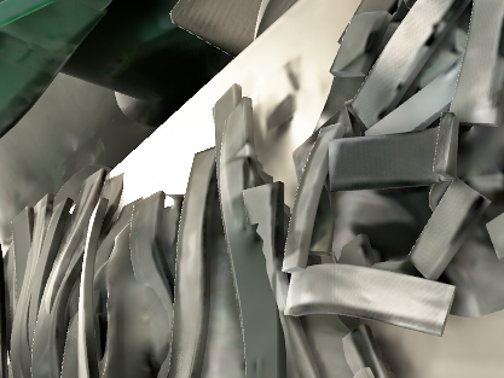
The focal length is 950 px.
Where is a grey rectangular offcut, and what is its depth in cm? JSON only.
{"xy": [435, 234], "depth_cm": 51.7}
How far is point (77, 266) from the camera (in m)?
0.764
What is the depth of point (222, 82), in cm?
75.6
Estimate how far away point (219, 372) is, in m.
0.626
